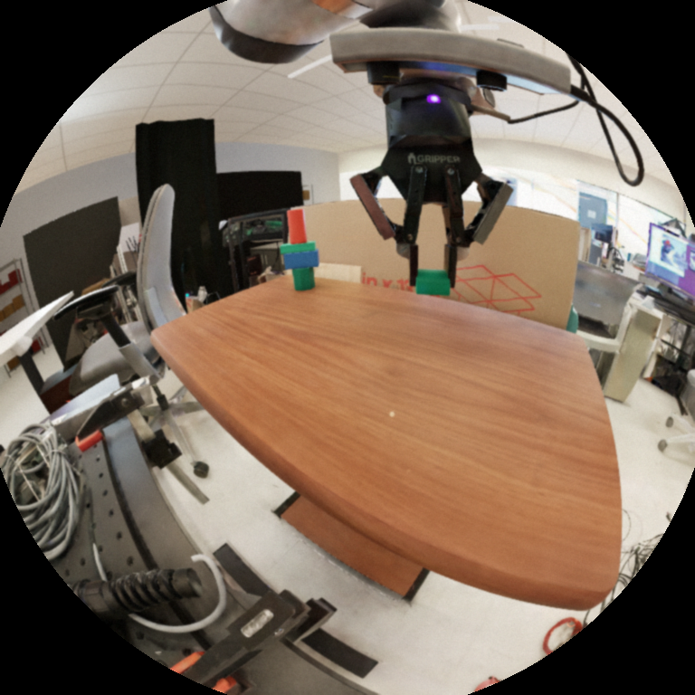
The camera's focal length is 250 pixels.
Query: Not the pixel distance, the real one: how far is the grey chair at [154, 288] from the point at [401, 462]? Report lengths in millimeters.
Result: 870
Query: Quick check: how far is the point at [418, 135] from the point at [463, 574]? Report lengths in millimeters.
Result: 269
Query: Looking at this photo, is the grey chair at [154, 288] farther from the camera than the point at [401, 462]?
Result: Yes
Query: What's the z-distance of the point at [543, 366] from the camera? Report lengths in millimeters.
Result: 206
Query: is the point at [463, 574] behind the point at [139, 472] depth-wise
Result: No
